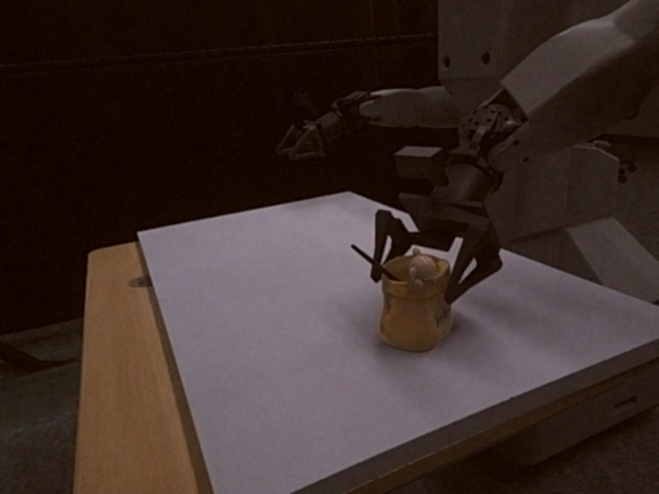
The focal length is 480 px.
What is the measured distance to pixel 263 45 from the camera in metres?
1.921

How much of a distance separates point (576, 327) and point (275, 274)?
40.5cm

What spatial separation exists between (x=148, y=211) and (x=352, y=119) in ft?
3.247

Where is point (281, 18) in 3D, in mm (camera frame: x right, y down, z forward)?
(-195, -922, 1952)

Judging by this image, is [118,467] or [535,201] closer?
[118,467]

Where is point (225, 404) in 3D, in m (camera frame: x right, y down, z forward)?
(-0.094, 0.142, 0.438)

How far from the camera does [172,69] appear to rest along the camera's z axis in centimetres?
173.8

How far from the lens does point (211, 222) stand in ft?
3.396

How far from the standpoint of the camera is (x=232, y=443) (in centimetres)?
38.9

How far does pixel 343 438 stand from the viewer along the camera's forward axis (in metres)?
0.383

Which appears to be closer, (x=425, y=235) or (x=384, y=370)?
(x=384, y=370)

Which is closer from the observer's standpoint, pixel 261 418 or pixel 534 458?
pixel 261 418

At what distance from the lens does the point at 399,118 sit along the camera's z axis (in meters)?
1.182

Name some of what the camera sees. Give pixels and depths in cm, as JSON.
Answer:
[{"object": "yellow holder", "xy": [421, 293], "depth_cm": 46.9}]

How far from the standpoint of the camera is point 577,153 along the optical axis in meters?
1.182

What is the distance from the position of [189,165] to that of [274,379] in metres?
1.509

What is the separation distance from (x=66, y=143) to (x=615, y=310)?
171.8cm

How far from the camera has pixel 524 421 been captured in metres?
0.429
